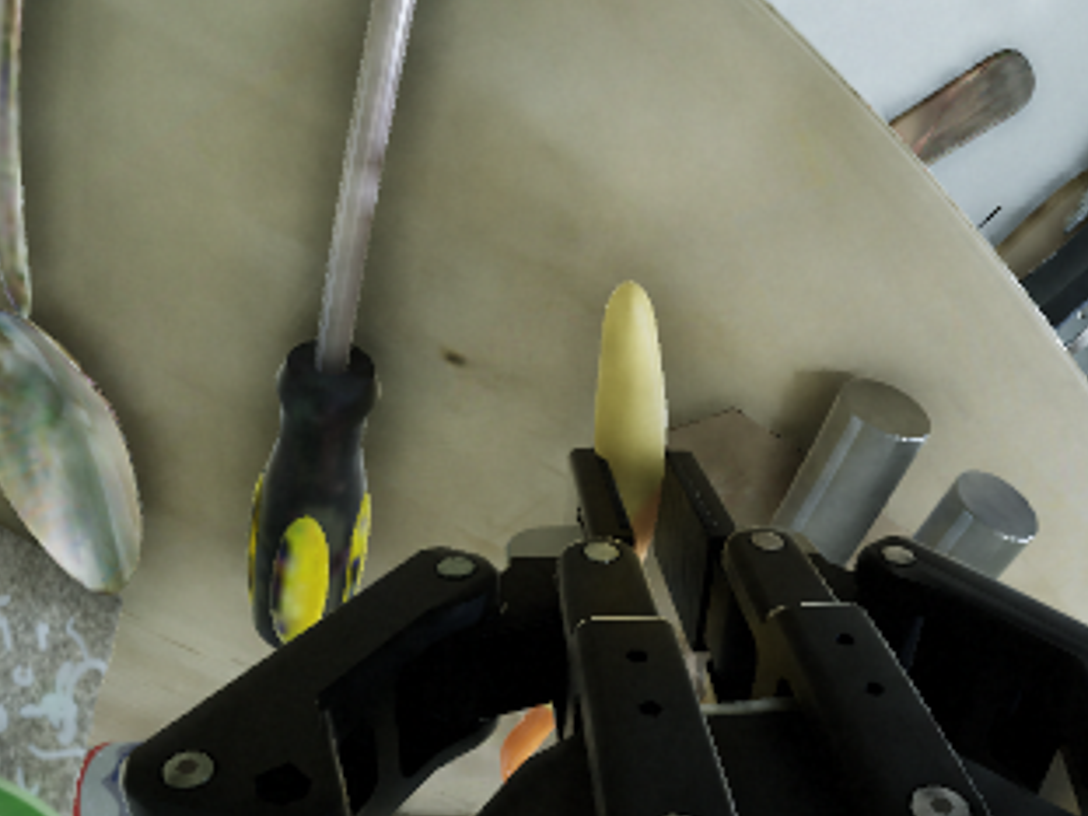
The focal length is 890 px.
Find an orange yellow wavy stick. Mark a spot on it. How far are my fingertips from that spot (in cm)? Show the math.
Where the fingertips would meet: pixel (625, 495), depth ≈ 16.7 cm
Orange yellow wavy stick: pixel (631, 464), depth ≈ 15.5 cm
Forward = object depth - fingertip depth = 15.5 - 16.7 = -1.2 cm
Right of the fingertips ≈ -0.1 cm
Down from the fingertips ≈ -0.6 cm
Straight-line distance = sqrt(forward^2 + right^2 + down^2) = sqrt((-1.2)^2 + (-0.1)^2 + (-0.6)^2) = 1.3 cm
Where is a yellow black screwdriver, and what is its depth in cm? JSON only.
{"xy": [316, 436], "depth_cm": 17.3}
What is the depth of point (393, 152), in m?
0.150
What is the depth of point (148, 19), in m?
0.132
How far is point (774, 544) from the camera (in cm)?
12.0
